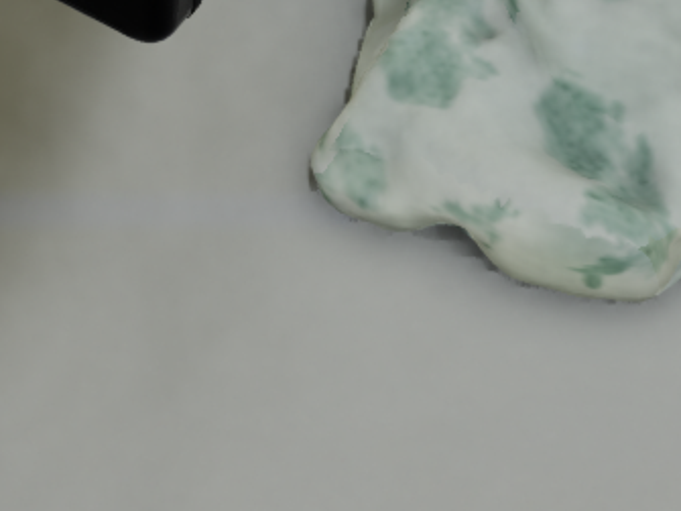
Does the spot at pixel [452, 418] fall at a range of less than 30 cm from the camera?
Nope.

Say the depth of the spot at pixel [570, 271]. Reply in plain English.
59.9 cm or so.

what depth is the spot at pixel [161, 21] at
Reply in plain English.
36.5 cm, roughly.

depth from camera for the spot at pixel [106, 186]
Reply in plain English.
It's 61.5 cm away.

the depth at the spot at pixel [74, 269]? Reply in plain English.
Looks like 60.6 cm.

